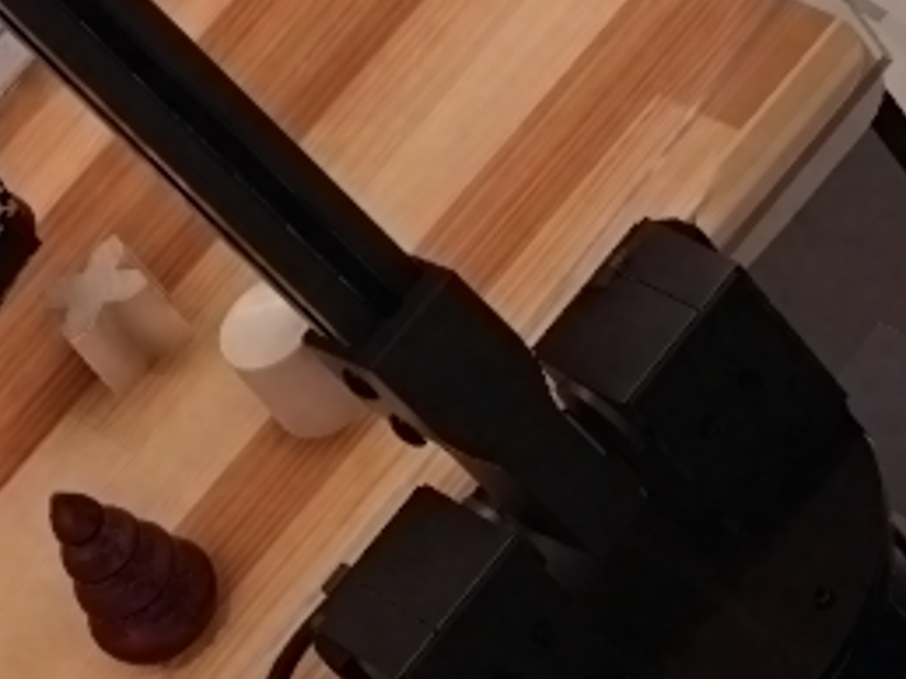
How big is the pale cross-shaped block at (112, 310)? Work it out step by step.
Real size ≈ 2.8 cm
Edges: (83, 273), (150, 358)
Apparent size = √((150 - 83)² + (358 - 273)²) = 108 px
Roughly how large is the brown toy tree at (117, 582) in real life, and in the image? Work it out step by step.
Real size ≈ 4.0 cm
Edges: (59, 553), (205, 626)
Apparent size = √((205 - 59)² + (626 - 553)²) = 163 px
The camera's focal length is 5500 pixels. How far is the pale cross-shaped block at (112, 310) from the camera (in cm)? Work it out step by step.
Depth = focal length · real size / apparent size = 5500 · 2.8 / 108 = 142.6 cm
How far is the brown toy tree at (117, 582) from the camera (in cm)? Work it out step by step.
Depth = focal length · real size / apparent size = 5500 · 4.0 / 163 = 135.0 cm
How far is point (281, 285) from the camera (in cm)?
104.6
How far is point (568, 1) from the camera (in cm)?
138.6
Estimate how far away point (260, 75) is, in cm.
143.7
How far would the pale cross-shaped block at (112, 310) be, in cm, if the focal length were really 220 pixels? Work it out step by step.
Depth = focal length · real size / apparent size = 220 · 2.8 / 108 = 5.7 cm
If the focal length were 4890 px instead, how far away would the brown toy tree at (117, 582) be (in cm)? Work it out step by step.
Depth = focal length · real size / apparent size = 4890 · 4.0 / 163 = 120.0 cm
